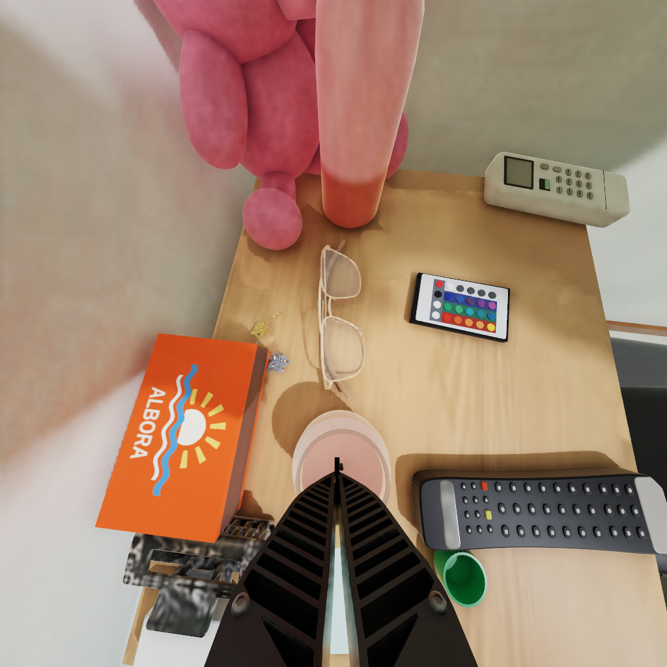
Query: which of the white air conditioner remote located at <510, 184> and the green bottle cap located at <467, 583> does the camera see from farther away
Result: the white air conditioner remote
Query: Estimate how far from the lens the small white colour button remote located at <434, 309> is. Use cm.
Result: 19.5 centimetres
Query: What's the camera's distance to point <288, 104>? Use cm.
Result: 15.8 centimetres
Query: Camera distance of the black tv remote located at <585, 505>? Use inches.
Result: 5.8 inches
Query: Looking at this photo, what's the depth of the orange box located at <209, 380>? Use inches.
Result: 5.8 inches
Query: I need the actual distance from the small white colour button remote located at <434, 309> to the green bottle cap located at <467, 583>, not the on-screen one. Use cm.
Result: 21.3 centimetres
